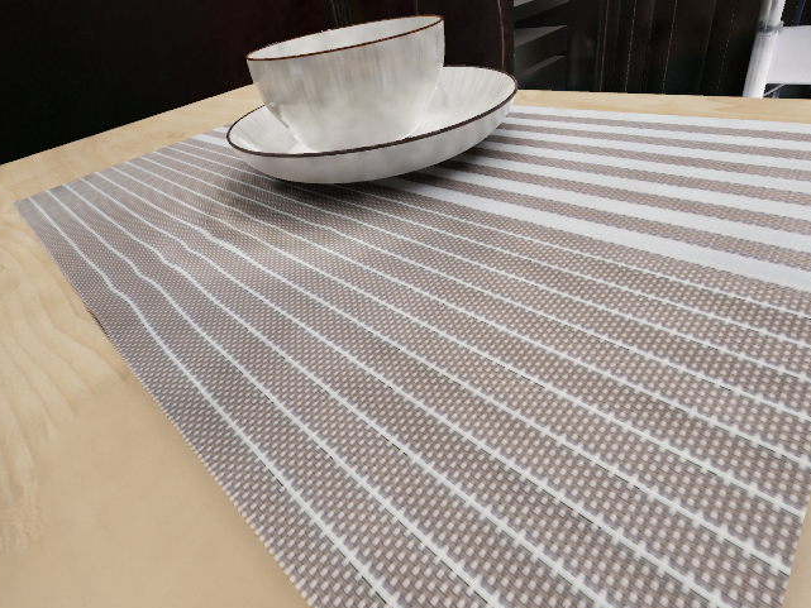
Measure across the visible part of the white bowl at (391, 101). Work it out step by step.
Physical size ≈ 9.9 cm
Edge pixels: (263, 103), (441, 70)
Size in pixels = √((441 - 263)² + (103 - 70)²) = 181 px
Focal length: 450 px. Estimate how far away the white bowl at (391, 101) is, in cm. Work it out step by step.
Depth = focal length · physical size / size in pixels = 450 · 9.9 / 181 = 24.6 cm
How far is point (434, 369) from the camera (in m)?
0.132
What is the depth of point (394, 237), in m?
0.202
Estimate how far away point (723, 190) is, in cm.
18.7
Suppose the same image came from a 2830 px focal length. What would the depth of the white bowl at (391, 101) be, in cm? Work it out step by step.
Depth = focal length · physical size / size in pixels = 2830 · 9.9 / 181 = 154.8 cm
